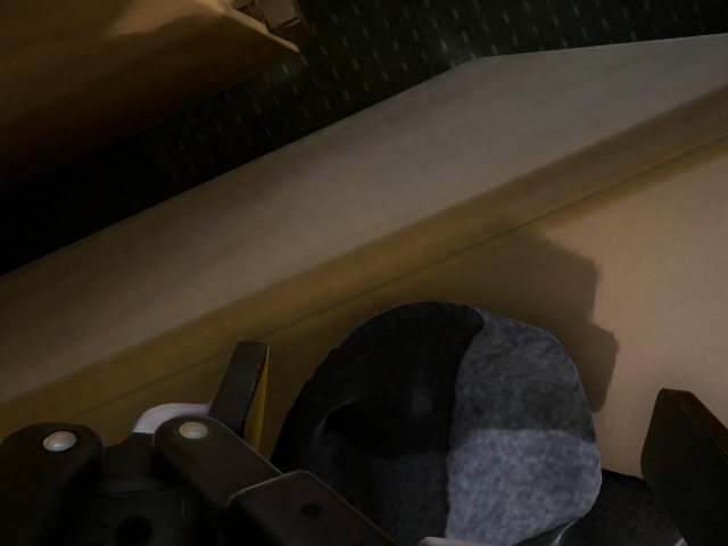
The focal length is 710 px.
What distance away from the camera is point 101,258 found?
464mm

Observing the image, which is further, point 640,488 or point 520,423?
point 640,488

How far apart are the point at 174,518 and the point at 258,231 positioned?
0.179 m

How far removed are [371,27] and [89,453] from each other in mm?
765

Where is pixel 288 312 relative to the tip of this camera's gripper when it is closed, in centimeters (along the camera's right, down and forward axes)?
(-3.9, -1.5, 0.1)

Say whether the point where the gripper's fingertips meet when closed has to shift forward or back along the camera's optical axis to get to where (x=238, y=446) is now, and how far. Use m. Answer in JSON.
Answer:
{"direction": "back", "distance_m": 0.065}

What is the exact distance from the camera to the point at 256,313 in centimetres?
17.5

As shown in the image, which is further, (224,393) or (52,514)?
(224,393)

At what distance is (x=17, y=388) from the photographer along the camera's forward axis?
0.199 metres

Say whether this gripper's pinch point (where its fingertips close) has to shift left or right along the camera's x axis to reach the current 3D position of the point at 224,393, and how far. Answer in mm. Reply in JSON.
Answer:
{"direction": "left", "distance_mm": 46}

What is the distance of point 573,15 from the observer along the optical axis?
2.642 ft

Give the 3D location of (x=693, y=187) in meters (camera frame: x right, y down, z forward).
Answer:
(0.075, -0.020, 0.162)

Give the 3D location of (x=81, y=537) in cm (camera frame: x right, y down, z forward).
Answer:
(-4.1, 3.8, 10.4)

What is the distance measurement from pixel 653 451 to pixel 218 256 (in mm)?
165

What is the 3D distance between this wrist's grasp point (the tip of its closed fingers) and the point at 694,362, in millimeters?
59

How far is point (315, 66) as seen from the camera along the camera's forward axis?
31.99 inches

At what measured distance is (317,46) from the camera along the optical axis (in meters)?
0.807

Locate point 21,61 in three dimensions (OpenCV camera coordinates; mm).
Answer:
(-94, -58, 196)

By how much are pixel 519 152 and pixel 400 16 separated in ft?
2.133

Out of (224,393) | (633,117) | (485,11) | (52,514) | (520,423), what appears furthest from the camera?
(485,11)

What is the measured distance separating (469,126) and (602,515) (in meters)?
0.167

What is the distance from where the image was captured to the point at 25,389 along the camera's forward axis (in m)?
0.193

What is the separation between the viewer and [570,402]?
0.529 ft

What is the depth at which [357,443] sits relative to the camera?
0.141m

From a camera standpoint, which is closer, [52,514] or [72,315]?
[52,514]

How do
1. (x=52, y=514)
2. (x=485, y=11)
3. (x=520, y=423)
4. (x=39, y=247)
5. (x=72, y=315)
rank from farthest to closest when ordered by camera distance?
(x=39, y=247), (x=485, y=11), (x=72, y=315), (x=520, y=423), (x=52, y=514)

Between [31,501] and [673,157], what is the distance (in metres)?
0.144
